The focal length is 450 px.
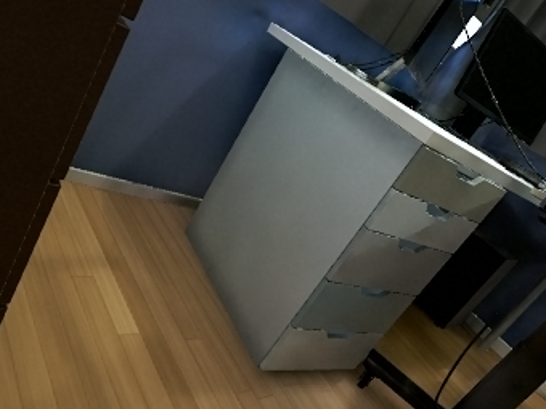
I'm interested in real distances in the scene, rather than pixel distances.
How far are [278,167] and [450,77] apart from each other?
107.9 cm

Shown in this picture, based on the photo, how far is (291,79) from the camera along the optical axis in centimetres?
129.1

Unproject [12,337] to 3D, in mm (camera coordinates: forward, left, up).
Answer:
(884, 510, -260)

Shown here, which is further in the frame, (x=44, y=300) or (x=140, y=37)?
(x=140, y=37)

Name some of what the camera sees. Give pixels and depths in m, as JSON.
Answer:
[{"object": "desk drawer", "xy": [352, 311], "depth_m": 1.200}]

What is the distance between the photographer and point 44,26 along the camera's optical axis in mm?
429

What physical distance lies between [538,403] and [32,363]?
6.672 feet

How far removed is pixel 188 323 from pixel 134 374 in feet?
0.807

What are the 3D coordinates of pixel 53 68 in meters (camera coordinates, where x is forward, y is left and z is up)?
(0.455, 0.222, 0.138)

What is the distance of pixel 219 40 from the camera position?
1.417m

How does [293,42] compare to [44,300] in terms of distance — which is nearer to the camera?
[44,300]

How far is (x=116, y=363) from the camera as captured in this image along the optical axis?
0.968 meters

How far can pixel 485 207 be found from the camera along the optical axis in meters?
1.171

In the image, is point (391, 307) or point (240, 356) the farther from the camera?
point (391, 307)

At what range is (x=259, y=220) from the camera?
50.77 inches

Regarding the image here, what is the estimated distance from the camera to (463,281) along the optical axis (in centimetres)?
200.8

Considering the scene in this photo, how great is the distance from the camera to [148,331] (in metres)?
1.096

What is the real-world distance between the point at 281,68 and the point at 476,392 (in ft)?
3.450
